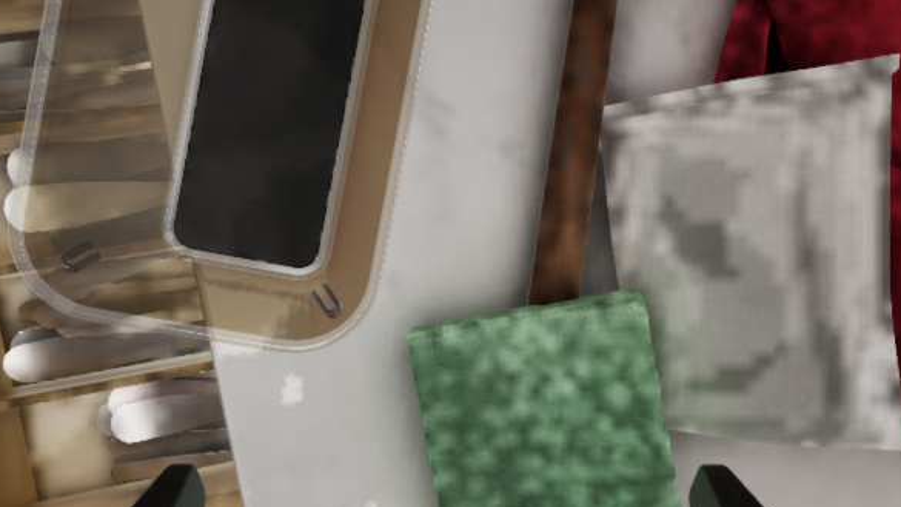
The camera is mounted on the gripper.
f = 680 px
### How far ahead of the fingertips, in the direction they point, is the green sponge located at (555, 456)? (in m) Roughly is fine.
0.05 metres

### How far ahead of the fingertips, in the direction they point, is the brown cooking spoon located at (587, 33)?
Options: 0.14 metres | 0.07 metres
0.14 metres

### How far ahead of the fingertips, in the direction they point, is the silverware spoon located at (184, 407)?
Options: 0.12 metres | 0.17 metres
0.17 metres

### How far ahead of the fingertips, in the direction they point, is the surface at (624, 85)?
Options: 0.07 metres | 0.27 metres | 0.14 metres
0.14 metres

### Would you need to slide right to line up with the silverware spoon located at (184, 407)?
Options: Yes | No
No

